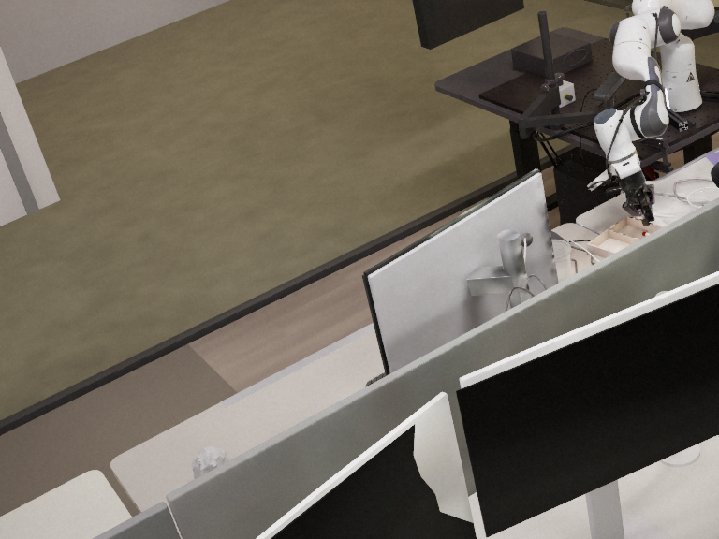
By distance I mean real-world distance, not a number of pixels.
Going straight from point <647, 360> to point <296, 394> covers one hundred twenty-two centimetres.
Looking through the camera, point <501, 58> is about four hundred eighty-one centimetres away.
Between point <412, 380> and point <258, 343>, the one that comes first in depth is point <412, 380>.
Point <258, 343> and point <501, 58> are one hundred fifty-four centimetres apart.
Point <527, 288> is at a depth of two hundred ninety centimetres.
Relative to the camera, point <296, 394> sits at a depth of three hundred eighteen centimetres.
